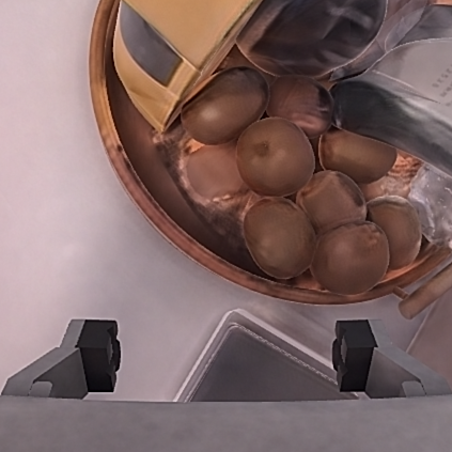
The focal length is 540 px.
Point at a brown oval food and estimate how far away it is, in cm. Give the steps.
Location: (282, 158)
Edges: (256, 121), (292, 194)
Apparent size = sqrt((292 - 256)^2 + (194 - 121)^2) = 81 px
True size: about 4.6 cm
Depth = focal length * true size / apparent size = 540 * 4.6 / 81 = 30.7 cm
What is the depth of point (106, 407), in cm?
12.2
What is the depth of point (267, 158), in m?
0.282
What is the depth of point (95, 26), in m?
0.278
